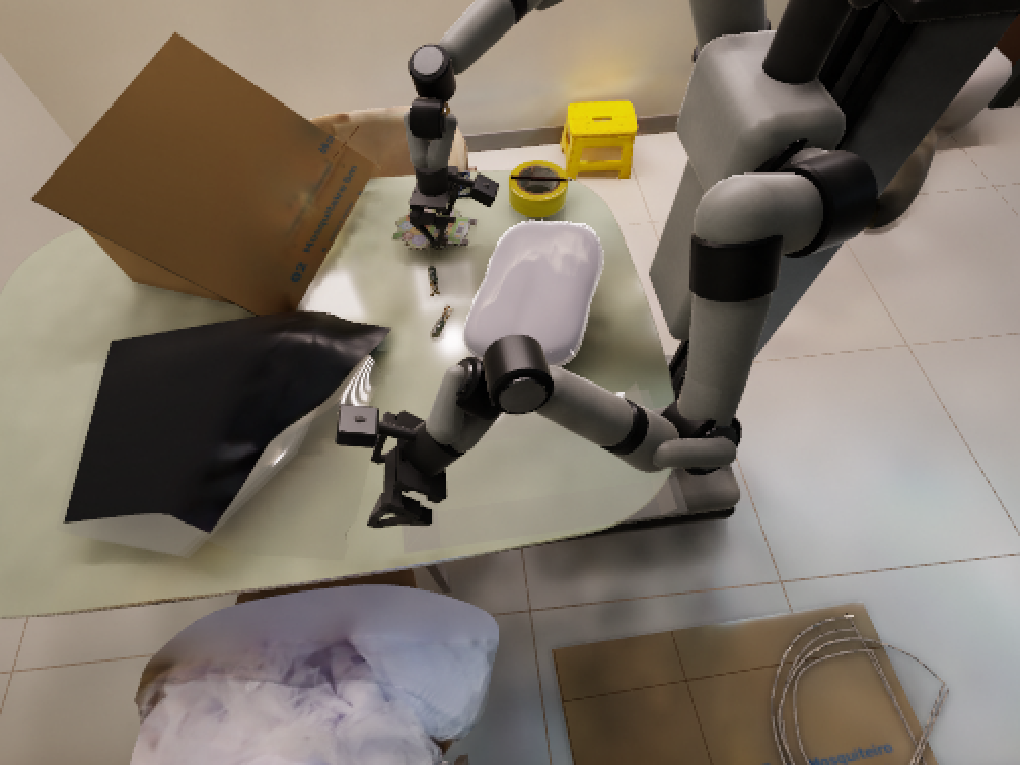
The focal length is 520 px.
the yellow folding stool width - 30.7 cm
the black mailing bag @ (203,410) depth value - 78.7 cm
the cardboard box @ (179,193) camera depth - 88.2 cm
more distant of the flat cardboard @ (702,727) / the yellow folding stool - The yellow folding stool
